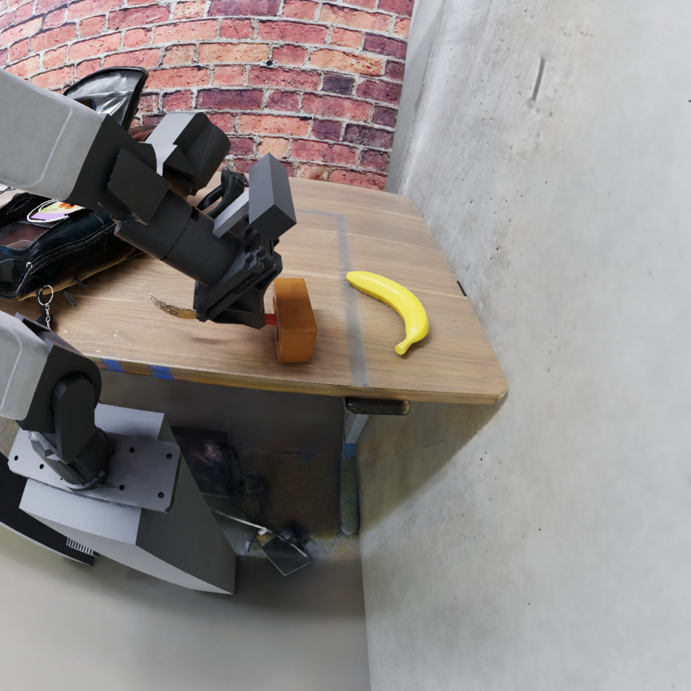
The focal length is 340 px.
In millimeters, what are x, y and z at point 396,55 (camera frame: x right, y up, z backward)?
(139, 789, -670)

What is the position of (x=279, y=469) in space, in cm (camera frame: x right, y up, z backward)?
(-24.2, -45.5, -116.4)

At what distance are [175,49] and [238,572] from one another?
5.053 ft

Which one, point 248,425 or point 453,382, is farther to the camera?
point 248,425

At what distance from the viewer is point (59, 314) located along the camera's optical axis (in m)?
0.363

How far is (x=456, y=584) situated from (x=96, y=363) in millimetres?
642

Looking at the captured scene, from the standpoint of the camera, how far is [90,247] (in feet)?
1.208

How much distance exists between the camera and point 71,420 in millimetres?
179

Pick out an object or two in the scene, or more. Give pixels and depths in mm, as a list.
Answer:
- yellow banana [411,312]: 463 mm
- orange brick block [285,306]: 381 mm

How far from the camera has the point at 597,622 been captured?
0.615 ft

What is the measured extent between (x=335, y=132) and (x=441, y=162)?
12.69 inches

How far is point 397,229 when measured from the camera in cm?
73.9

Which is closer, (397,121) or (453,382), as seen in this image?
(453,382)

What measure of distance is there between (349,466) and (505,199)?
1028mm

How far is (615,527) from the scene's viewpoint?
0.218m

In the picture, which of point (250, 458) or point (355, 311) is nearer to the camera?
point (355, 311)

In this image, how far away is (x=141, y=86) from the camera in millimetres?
354

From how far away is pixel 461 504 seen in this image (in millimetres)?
502
